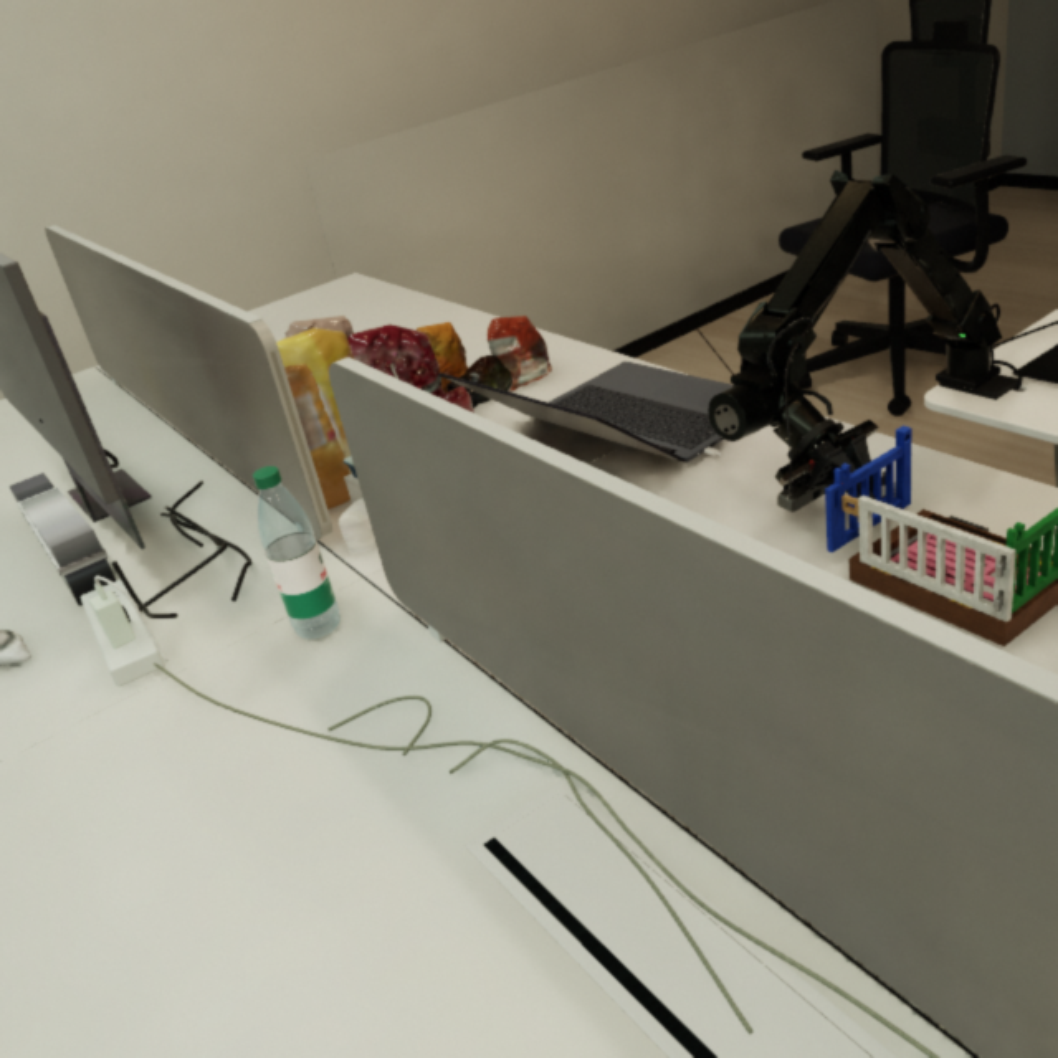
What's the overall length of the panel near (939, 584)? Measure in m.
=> 0.18 m
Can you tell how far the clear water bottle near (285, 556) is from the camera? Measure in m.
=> 1.25 m
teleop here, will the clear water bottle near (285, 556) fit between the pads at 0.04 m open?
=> nope
